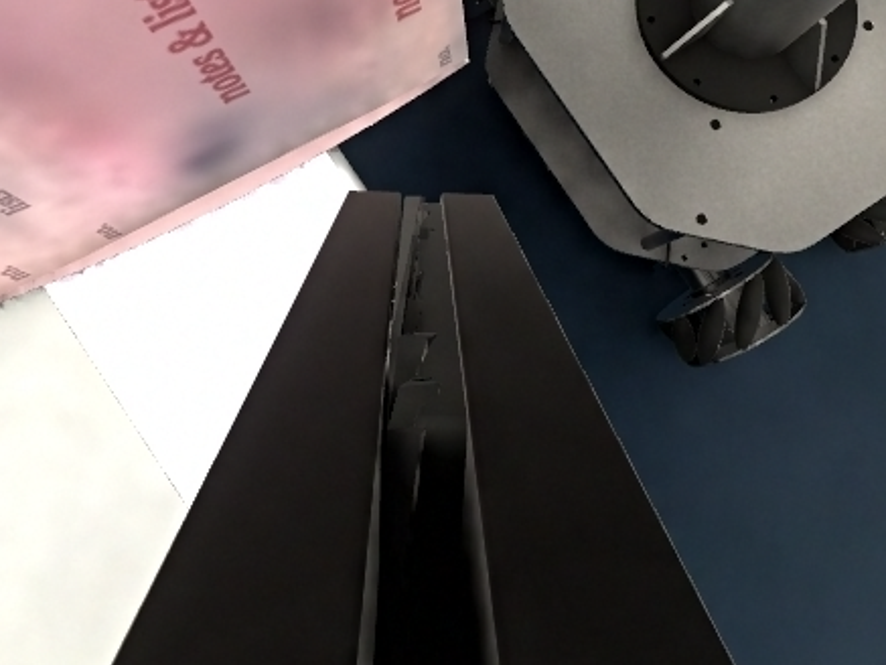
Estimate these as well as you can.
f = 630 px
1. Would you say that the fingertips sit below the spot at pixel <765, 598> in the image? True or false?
False
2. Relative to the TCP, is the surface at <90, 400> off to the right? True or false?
False
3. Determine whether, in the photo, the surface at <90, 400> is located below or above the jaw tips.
Below
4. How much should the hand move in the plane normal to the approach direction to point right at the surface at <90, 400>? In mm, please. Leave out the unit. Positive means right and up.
[-121, -98]
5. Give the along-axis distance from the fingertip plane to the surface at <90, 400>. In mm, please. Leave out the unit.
124
